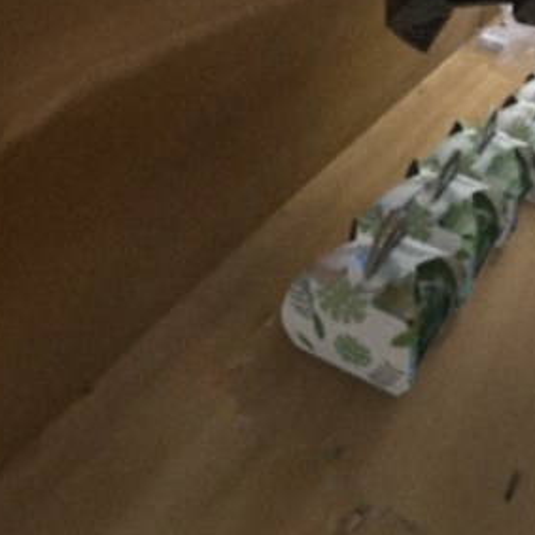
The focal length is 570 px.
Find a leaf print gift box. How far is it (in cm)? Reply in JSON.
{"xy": [380, 316], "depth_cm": 24.7}
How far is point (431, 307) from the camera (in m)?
0.270
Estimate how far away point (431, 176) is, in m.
0.312
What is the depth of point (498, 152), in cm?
34.2
